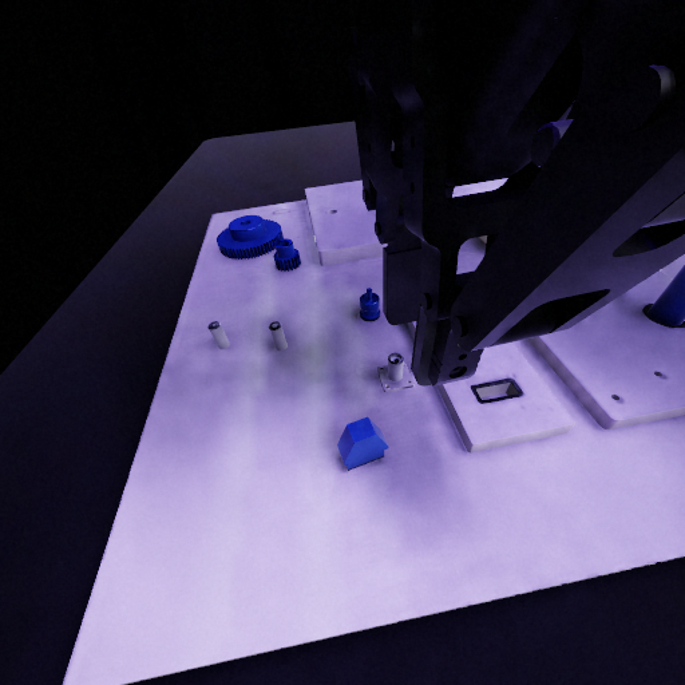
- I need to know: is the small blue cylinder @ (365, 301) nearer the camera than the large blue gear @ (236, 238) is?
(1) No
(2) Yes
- (2)
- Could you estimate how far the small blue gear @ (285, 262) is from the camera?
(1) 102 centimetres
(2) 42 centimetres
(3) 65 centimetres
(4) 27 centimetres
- (4)
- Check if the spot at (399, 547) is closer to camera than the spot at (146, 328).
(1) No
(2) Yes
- (2)
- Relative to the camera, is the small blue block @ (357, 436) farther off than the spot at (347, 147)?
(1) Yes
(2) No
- (2)
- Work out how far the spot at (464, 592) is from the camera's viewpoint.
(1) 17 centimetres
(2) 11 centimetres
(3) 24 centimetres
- (2)
